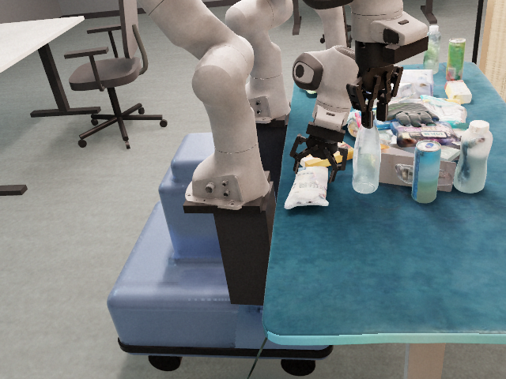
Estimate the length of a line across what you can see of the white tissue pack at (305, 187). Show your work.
Actual size: about 8.7 cm
Edge pixels: (291, 187), (326, 187)
Size in the image = 326 - 291 = 35 px
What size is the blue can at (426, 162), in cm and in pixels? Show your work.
Actual size: about 15.2 cm
Edge pixels: (423, 202), (428, 139)
Size in the image = sqrt((428 - 423)^2 + (202 - 139)^2) = 63 px
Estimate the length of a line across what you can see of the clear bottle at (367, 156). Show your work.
Actual size: about 6.8 cm
Edge pixels: (352, 156), (380, 156)
Size in the image = 380 - 352 = 28 px
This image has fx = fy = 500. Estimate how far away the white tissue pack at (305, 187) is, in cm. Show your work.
Depth = focal length * actual size / size in the image = 500 * 8.7 / 35 = 124.3 cm
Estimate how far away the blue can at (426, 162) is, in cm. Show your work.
Depth = focal length * actual size / size in the image = 500 * 15.2 / 63 = 120.6 cm
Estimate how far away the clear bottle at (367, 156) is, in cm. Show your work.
Depth = focal length * actual size / size in the image = 500 * 6.8 / 28 = 121.4 cm
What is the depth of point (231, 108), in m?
1.119
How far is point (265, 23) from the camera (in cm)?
151.4
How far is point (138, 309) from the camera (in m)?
1.563
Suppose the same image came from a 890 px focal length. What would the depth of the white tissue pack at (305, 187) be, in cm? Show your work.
Depth = focal length * actual size / size in the image = 890 * 8.7 / 35 = 221.2 cm
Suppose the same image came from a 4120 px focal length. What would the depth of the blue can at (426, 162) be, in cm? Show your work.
Depth = focal length * actual size / size in the image = 4120 * 15.2 / 63 = 994.0 cm
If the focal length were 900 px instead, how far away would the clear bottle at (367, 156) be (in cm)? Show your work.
Depth = focal length * actual size / size in the image = 900 * 6.8 / 28 = 218.6 cm
